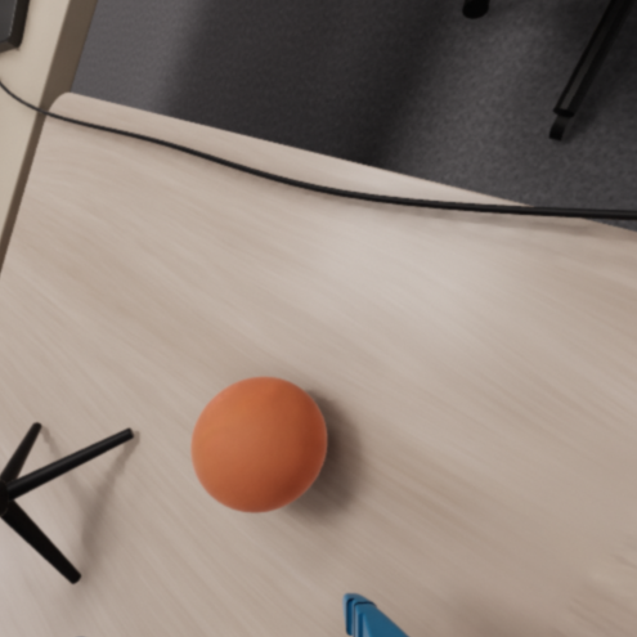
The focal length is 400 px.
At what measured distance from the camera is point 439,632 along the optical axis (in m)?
0.20

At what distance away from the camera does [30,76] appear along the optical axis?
1.523 ft

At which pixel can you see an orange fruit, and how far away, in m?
[241, 460], 0.184 m

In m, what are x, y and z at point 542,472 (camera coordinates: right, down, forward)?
(0.101, 0.070, 0.188)

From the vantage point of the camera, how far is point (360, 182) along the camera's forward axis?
0.803 ft

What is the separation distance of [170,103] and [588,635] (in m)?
1.73

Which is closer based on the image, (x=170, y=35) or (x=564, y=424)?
(x=564, y=424)

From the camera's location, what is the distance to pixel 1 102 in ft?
1.63

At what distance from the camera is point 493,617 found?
191 mm

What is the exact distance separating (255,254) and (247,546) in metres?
0.20

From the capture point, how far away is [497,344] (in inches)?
7.94

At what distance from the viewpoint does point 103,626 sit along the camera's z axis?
321 mm

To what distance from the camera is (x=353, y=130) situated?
1.10 metres

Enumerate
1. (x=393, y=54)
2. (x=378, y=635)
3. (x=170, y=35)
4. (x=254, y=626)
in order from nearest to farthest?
(x=378, y=635), (x=254, y=626), (x=393, y=54), (x=170, y=35)

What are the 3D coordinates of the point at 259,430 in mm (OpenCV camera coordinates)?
(-28, 52, 187)

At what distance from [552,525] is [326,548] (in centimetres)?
11.9

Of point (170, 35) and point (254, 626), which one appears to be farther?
point (170, 35)

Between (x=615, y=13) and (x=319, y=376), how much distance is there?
35.81 inches
